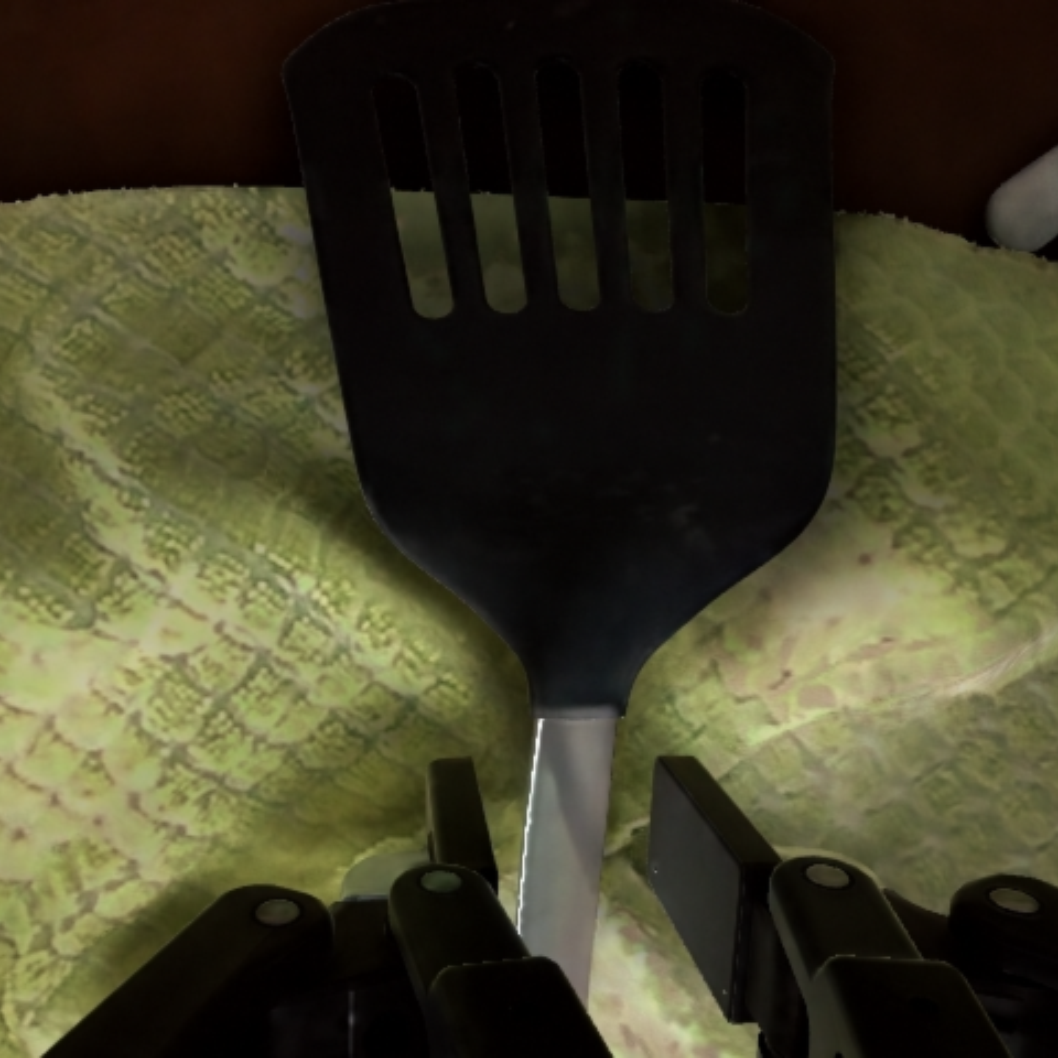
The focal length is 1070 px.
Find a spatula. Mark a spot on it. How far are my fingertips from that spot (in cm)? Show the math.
Where the fingertips would meet: pixel (558, 809), depth ≈ 16.7 cm
Spatula: pixel (470, 455), depth ≈ 14.4 cm
Ahead = object depth − fingertip depth = 14.4 − 16.7 = -2.3 cm
Right of the fingertips ≈ -1.5 cm
Down from the fingertips ≈ -5.4 cm
Total distance = √(ahead² + right² + down²) = √((-2.3)² + (-1.5)² + (-5.4)²) = 6.1 cm
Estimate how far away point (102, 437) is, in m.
0.162
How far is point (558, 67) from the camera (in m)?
0.184
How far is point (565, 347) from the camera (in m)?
0.151
